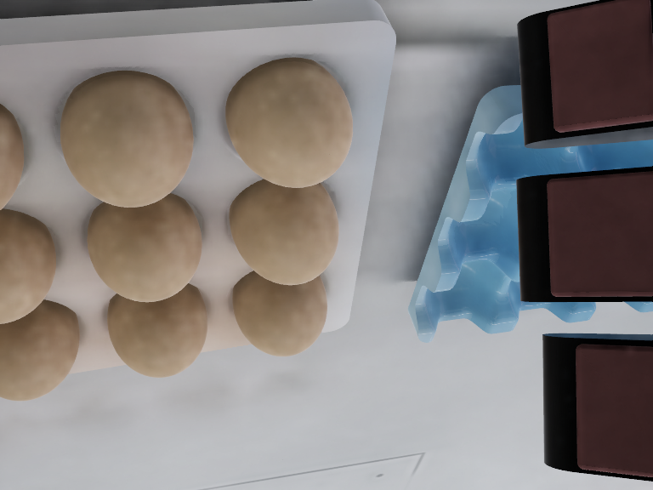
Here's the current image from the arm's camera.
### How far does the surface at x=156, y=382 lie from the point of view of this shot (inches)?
roughly 16 inches

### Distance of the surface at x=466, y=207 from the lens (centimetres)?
roughly 30 centimetres

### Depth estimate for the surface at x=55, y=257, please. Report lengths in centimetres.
roughly 27 centimetres

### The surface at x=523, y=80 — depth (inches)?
roughly 6 inches

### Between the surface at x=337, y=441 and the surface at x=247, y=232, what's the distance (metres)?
roughly 0.29 metres

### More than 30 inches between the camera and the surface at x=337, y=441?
no

